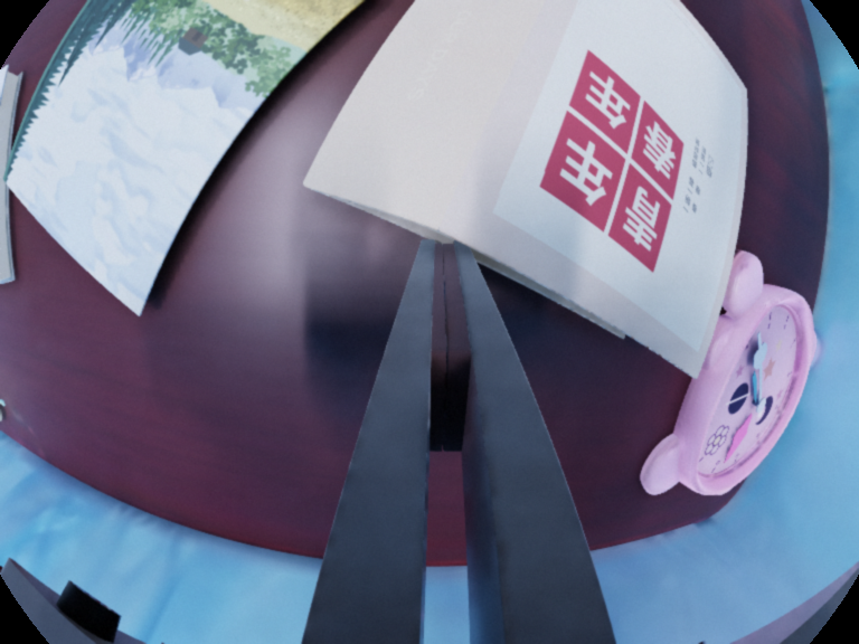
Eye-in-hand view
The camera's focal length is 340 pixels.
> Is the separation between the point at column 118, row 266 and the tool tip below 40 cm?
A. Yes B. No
A.
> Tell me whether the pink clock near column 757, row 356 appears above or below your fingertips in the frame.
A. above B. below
B.
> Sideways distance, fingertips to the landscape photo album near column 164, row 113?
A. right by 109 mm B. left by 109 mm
B.
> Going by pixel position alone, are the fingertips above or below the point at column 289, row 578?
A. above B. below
A.
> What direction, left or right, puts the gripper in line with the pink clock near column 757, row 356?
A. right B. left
A.
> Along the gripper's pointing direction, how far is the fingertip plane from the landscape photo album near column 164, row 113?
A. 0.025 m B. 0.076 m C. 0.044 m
A.
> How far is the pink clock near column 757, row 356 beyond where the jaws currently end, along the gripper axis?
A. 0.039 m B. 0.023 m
A.
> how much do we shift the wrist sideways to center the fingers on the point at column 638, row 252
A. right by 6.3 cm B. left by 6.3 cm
A.
